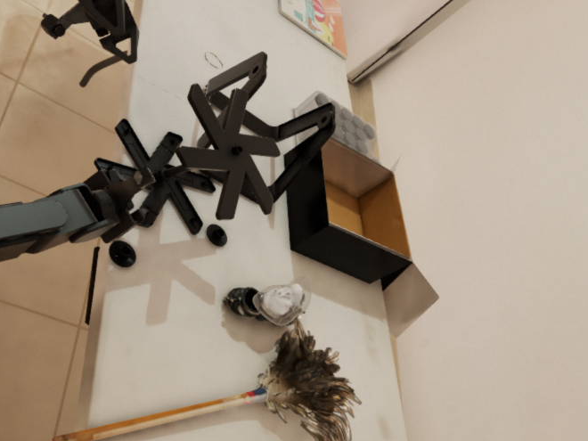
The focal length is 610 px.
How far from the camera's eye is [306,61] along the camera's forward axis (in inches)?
72.94

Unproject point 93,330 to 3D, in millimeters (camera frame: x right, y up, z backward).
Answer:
(-321, -175, -974)

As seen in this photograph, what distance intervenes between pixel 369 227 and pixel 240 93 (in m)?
0.612

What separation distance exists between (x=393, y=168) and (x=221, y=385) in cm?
84.2

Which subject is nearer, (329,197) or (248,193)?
(248,193)

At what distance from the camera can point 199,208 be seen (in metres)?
1.233

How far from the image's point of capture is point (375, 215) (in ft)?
5.214

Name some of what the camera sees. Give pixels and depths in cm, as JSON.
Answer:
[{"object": "feather duster", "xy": [321, 394], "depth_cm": 109.3}, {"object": "colourful illustrated slab", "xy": [314, 11], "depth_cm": 202.7}]

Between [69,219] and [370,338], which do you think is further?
[370,338]

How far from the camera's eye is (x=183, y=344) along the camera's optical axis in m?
1.048

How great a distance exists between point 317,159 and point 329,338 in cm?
41.1

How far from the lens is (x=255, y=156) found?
1446 millimetres

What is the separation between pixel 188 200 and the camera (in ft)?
3.970

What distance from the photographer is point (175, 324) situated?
3.460ft

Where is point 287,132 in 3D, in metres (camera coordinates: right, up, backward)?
(-0.016, 0.214, -1.482)

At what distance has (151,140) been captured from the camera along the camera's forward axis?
123.1 cm

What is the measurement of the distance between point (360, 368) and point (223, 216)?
1.750ft

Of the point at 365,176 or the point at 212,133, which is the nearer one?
the point at 212,133
